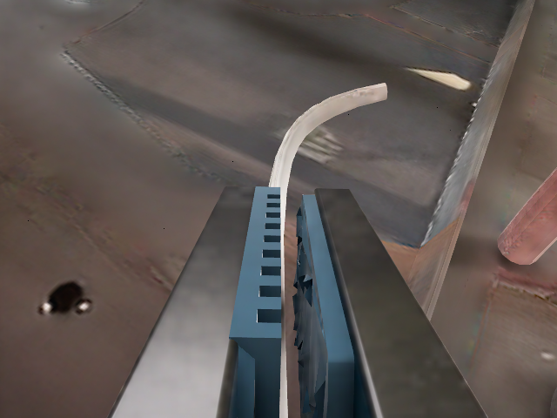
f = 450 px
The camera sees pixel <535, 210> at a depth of 16.4 cm.
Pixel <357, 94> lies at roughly 12.0 cm from the camera.
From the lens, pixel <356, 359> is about 3.3 cm away.
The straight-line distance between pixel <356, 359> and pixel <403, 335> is 0.5 cm.
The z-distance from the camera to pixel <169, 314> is 3.7 cm.
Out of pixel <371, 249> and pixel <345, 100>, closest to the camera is pixel <371, 249>.
